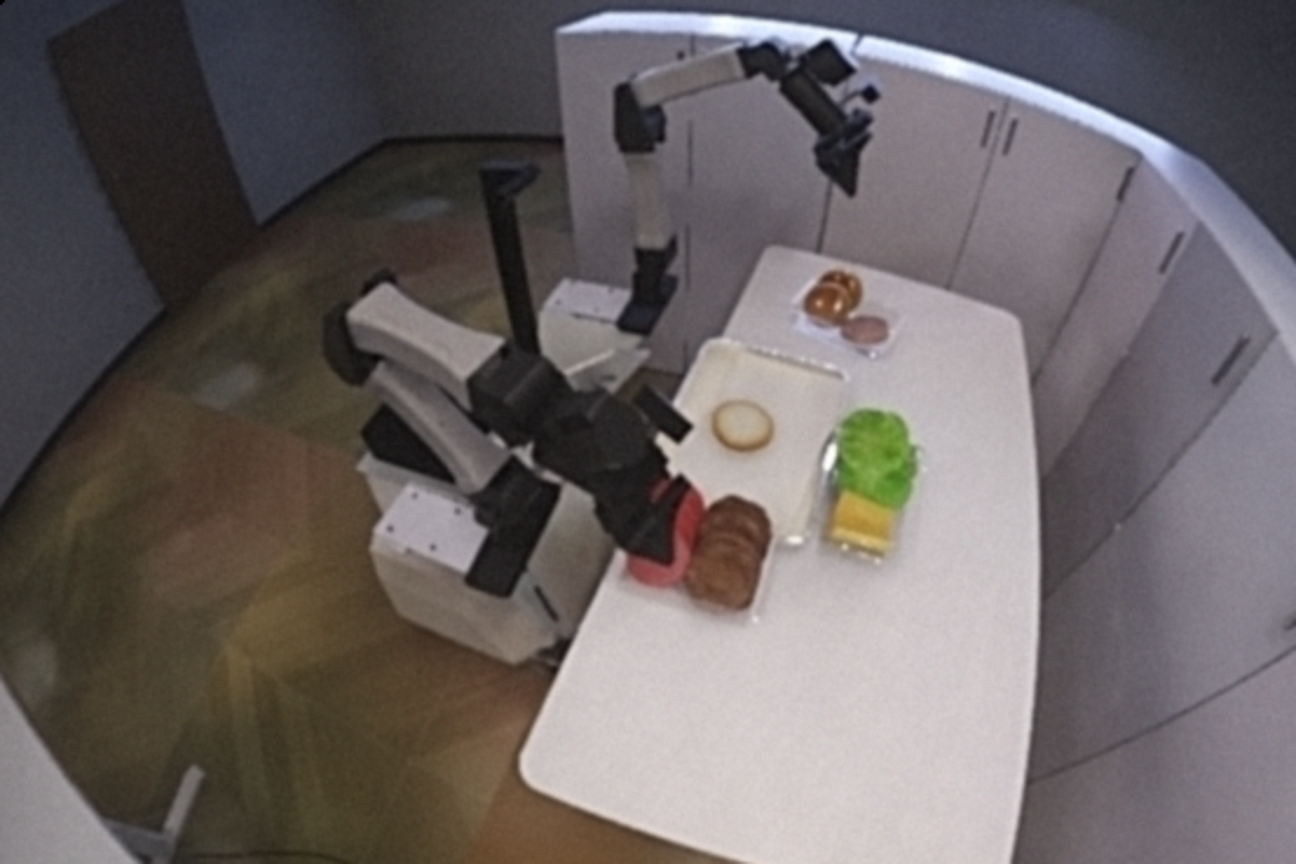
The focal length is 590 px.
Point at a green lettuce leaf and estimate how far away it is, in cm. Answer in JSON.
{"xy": [865, 439], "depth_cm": 81.9}
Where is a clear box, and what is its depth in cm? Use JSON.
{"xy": [908, 523], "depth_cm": 78.9}
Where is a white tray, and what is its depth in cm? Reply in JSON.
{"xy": [715, 371], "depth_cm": 99.6}
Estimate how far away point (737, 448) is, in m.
0.876
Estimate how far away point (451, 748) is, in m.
1.395
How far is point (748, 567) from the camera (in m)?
0.714
